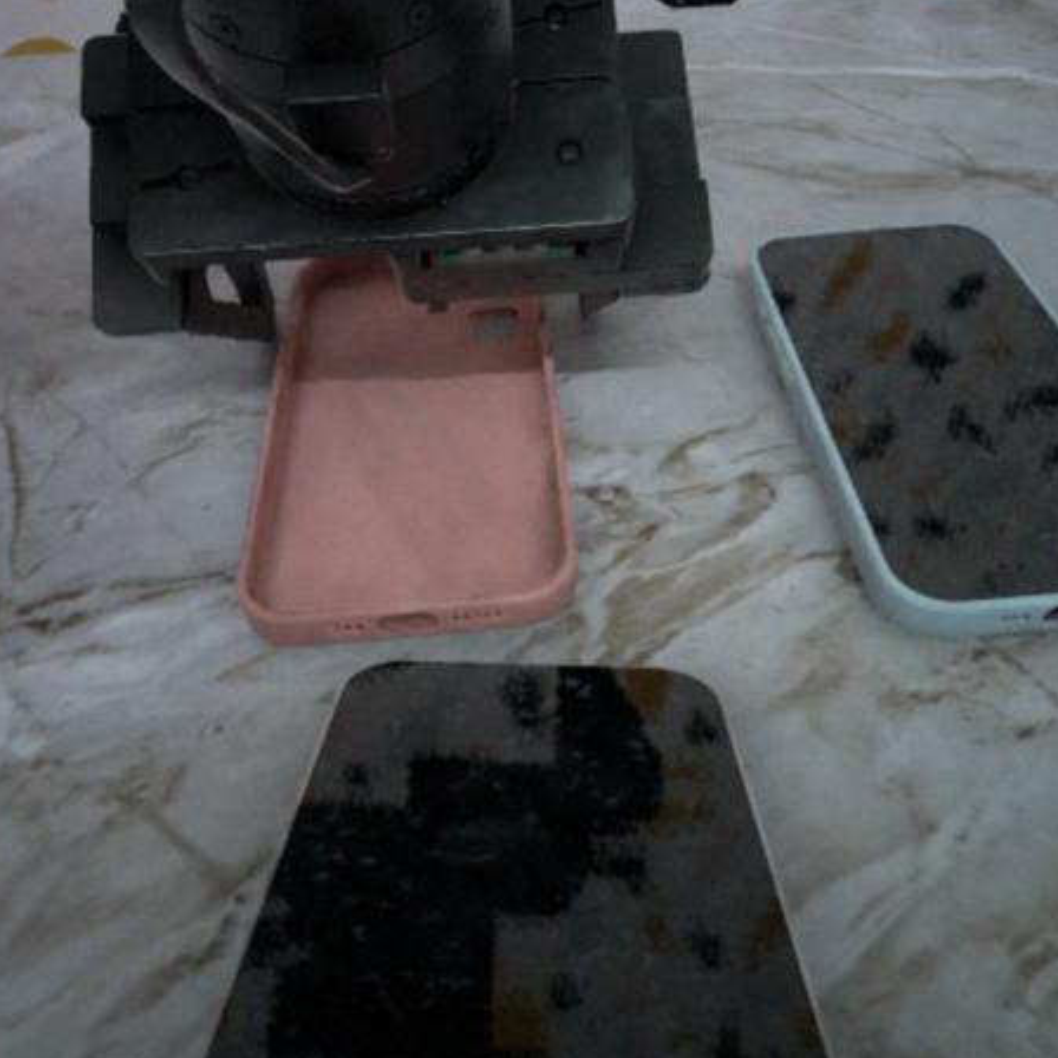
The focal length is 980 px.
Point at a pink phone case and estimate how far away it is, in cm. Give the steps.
Location: (390, 501)
Edge pixels: (257, 457), (561, 429)
Size in pixels = sqrt((561 - 257)^2 + (457 - 429)^2) = 305 px
True size: about 7.6 cm
Distance from the camera = focal length * true size / size in pixels = 980 * 7.6 / 305 = 24.4 cm
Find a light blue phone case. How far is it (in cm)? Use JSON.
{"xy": [943, 612], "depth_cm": 19.5}
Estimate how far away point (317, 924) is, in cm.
12.7
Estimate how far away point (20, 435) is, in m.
0.268
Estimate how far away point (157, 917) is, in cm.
16.9
